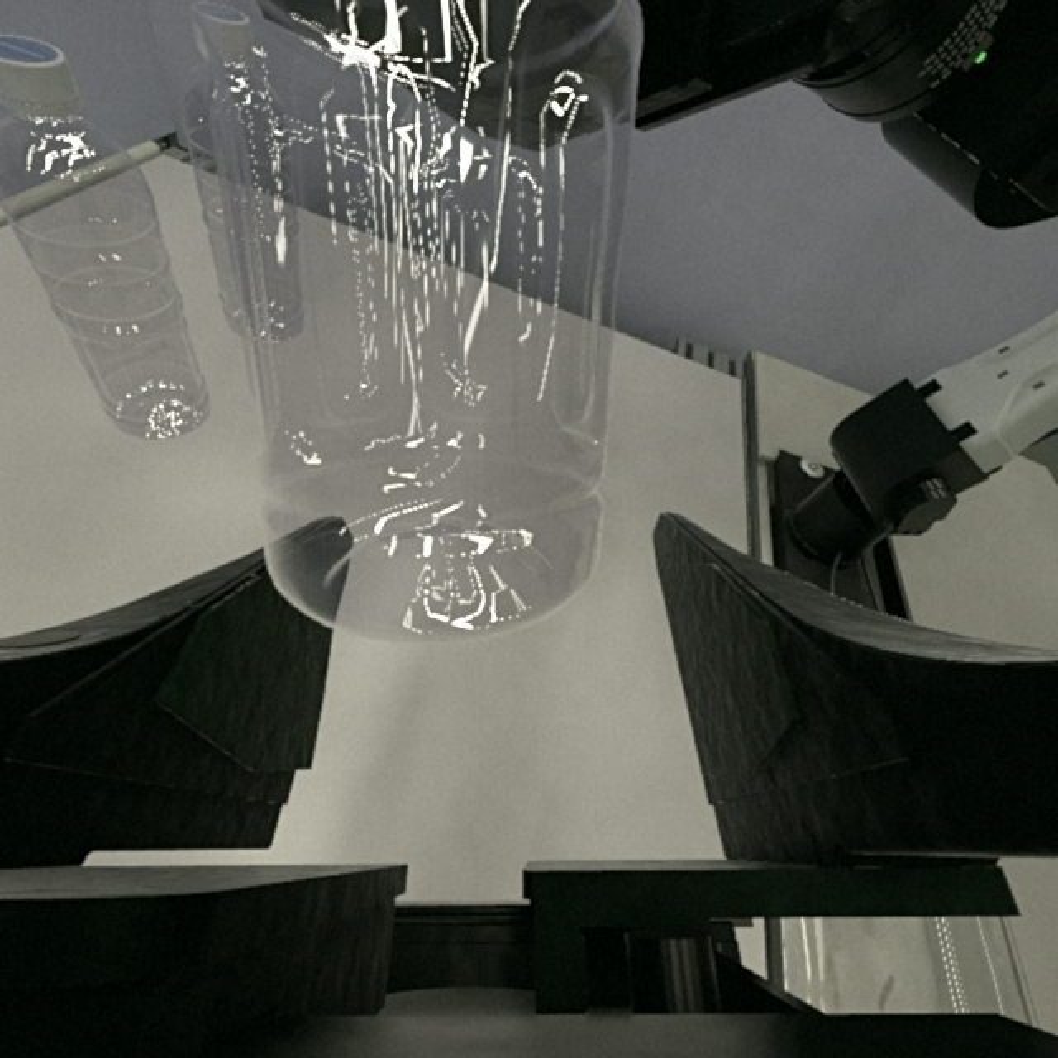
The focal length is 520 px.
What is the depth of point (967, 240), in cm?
53.4
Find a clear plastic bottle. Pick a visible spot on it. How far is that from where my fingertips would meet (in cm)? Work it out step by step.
Where the fingertips would meet: at (496, 501), depth ≈ 13.7 cm
Clear plastic bottle: at (409, 458), depth ≈ 7.3 cm
Ahead = object depth - fingertip depth = 7.3 - 13.7 = -6.4 cm
Right of the fingertips ≈ -0.8 cm
Down from the fingertips ≈ -0.3 cm
Total distance = √(ahead² + right² + down²) = √((-6.4)² + (-0.8)² + (-0.3)²) = 6.5 cm
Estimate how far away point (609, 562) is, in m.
0.413
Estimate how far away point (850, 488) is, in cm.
41.3
